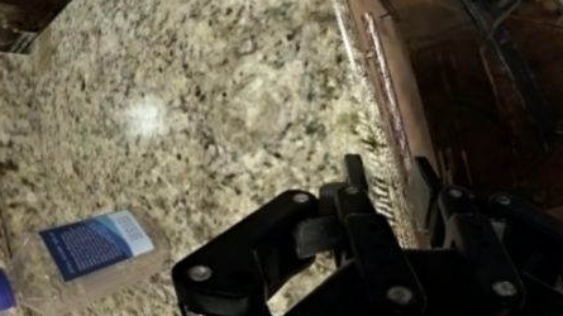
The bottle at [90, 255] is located 23.2 cm from the end effector's fingertips.
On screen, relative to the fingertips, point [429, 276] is lower.
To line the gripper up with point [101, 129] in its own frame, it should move 27.5 cm left and 3.0 cm down.
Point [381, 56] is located 16.3 cm from the end effector's fingertips.
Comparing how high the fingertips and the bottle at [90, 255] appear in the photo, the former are higher.
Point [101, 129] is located 32.2 cm from the end effector's fingertips.
